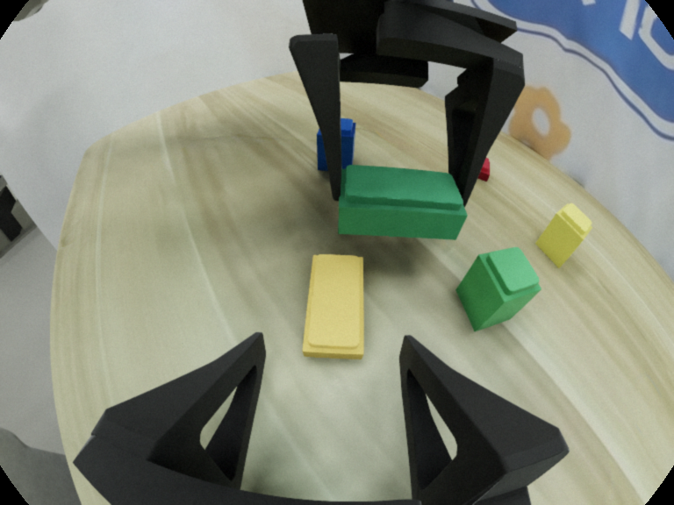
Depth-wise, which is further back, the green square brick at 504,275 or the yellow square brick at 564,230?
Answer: the yellow square brick
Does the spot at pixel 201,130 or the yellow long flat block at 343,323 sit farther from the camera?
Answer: the spot at pixel 201,130
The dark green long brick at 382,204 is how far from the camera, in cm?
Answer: 12.6 centimetres
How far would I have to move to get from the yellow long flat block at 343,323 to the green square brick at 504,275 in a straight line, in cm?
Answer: 8.9 centimetres
